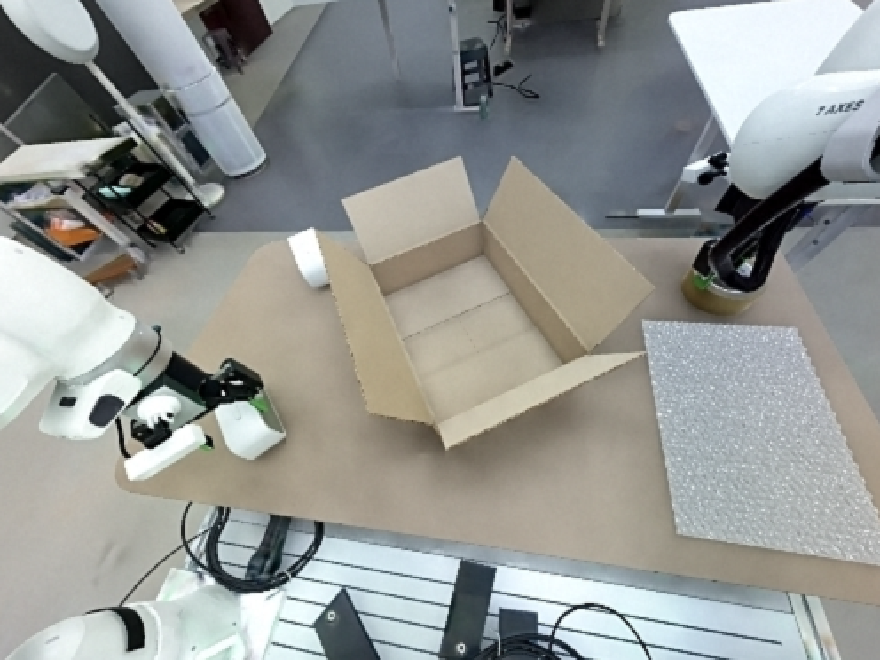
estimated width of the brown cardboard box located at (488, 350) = 36.7 centimeters
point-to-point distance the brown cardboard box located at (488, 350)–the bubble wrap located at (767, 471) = 42.9 centimeters
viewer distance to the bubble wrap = 45.8 centimeters
